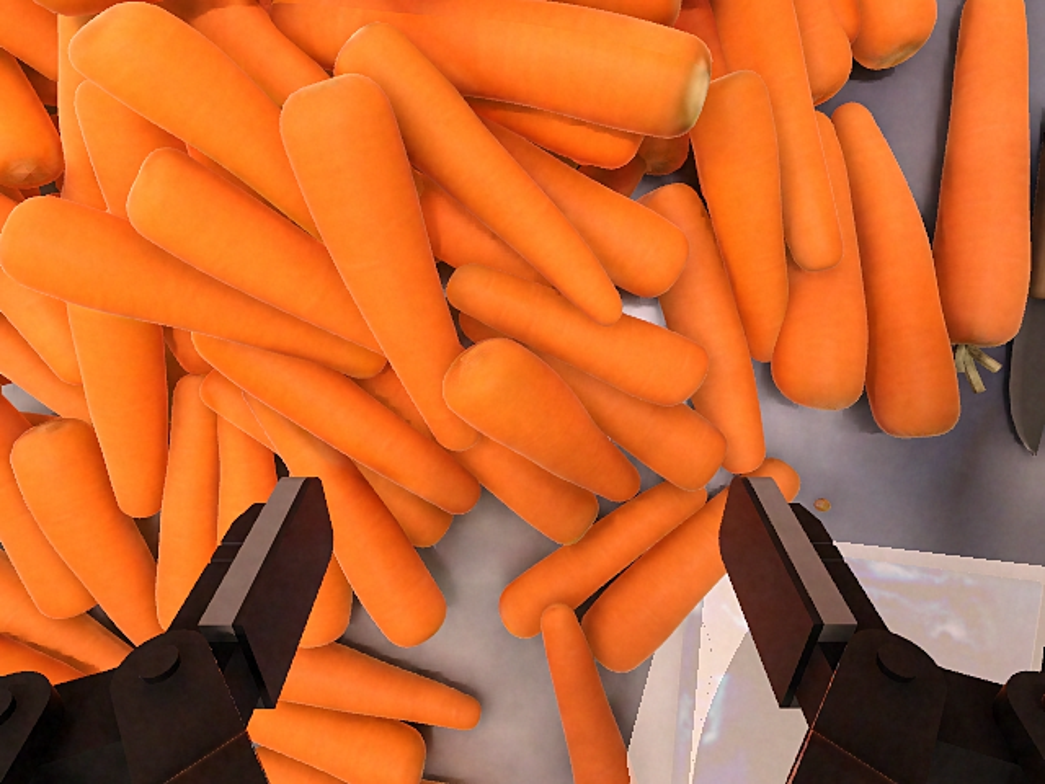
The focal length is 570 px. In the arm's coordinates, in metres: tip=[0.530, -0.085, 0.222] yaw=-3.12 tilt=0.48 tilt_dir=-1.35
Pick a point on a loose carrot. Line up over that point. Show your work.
Loose carrot: pixel (990, 191)
Going straight down, the gripper lands at: (557, 412)
Error right in the image ≈ 0.223 m
Error up in the image ≈ 0.112 m
Image right, in the arm's axes = (cos(yaw), sin(yaw)) = (cos(-3.12), sin(-3.12)) = (-1.000, -0.022)
Image up, in the arm's axes = (-sin(yaw), cos(yaw)) = (0.022, -1.000)
Move = error right × image right + error up × image up = 0.223 × (-1.000, -0.022) + 0.112 × (0.022, -1.000) = (-0.221, -0.117) m
New position = tip + move = (0.530, -0.085) + (-0.221, -0.117) = (0.309, -0.202) m
Distance to move = √((-0.221)² + (-0.117)²) = 0.250 m
Lined up already (within 0.02 m)? 0.250 ≥ 0.02, so no
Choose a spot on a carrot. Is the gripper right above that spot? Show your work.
Carrot: pixel (448, 131)
Going straight down, the gripper lands at: (557, 412)
Error right in the image ≈ -0.045 m
Error up in the image ≈ 0.126 m
Image right, in the arm's axes = (cos(yaw), sin(yaw)) = (cos(-3.12), sin(-3.12)) = (-1.000, -0.022)
Image up, in the arm's axes = (-sin(yaw), cos(yaw)) = (0.022, -1.000)
Move = error right × image right + error up × image up = -0.045 × (-1.000, -0.022) + 0.126 × (0.022, -1.000) = (0.048, -0.125) m
New position = tip + move = (0.530, -0.085) + (0.048, -0.125) = (0.578, -0.210) m
Distance to move = √(0.048² + (-0.125)²) = 0.134 m
Lined up (within 0.02 m)? 0.134 ≥ 0.02, so no
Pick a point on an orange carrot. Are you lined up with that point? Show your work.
Orange carrot: pixel (265, 379)
Going straight down, the gripper lands at: (557, 412)
Error right in the image ≈ -0.155 m
Error up in the image ≈ 0.016 m
Image right, in the arm's axes = (cos(yaw), sin(yaw)) = (cos(-3.12), sin(-3.12)) = (-1.000, -0.022)
Image up, in the arm's axes = (-sin(yaw), cos(yaw)) = (0.022, -1.000)
Move = error right × image right + error up × image up = -0.155 × (-1.000, -0.022) + 0.016 × (0.022, -1.000) = (0.155, -0.013) m
New position = tip + move = (0.530, -0.085) + (0.155, -0.013) = (0.685, -0.098) m
Distance to move = √(0.155² + (-0.013)²) = 0.156 m
Lined up (within 0.02 m)? 0.156 ≥ 0.02, so no
